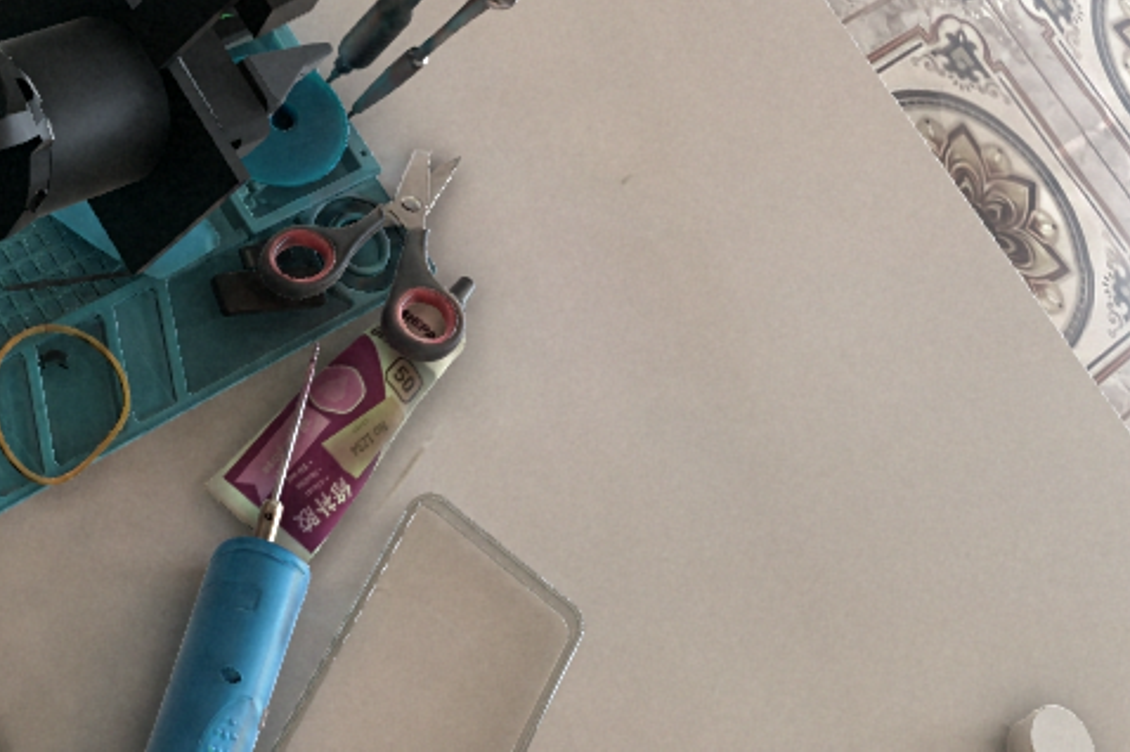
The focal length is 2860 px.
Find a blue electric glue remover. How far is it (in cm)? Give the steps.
Pixel: (237, 639)
Edges: (221, 543), (309, 573)
Apparent size = √((309 − 221)² + (573 − 543)²) = 93 px
Physical size ≈ 3.1 cm
Depth = focal length × physical size / apparent size = 2860 × 3.1 / 93 = 95.3 cm
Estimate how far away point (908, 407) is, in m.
1.206
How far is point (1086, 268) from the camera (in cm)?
246.5
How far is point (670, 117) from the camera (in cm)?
121.4
